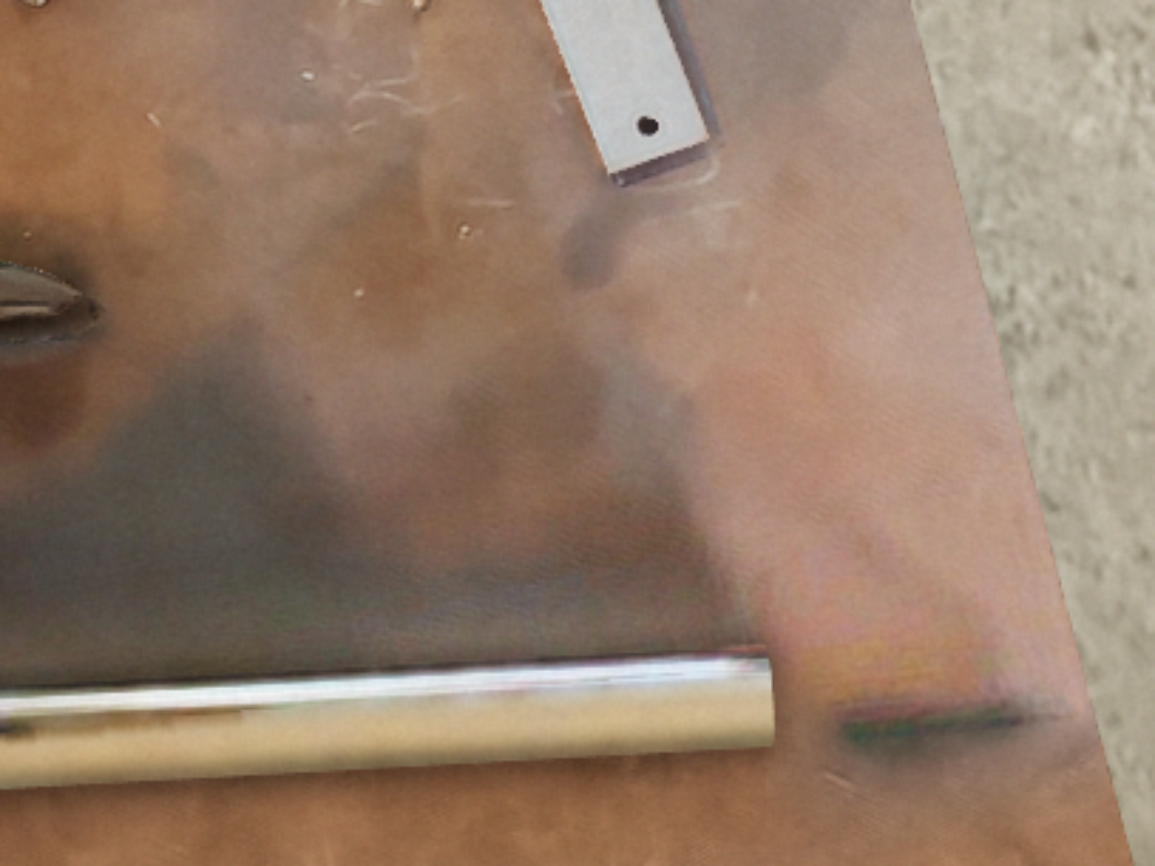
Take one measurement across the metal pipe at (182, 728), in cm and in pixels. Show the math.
Actual span: about 3.8 cm
Opposite edges: (180, 675), (185, 777)
Apparent span = sqrt((185 - 180)^2 + (777 - 675)^2) = 102 px
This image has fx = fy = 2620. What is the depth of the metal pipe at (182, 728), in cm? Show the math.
Depth = focal length * actual span / apparent span = 2620 * 3.8 / 102 = 97.6 cm
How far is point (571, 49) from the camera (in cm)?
105.3
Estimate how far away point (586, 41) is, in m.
1.054
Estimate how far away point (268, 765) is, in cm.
98.6
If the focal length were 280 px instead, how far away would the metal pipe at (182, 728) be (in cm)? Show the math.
Depth = focal length * actual span / apparent span = 280 * 3.8 / 102 = 10.4 cm
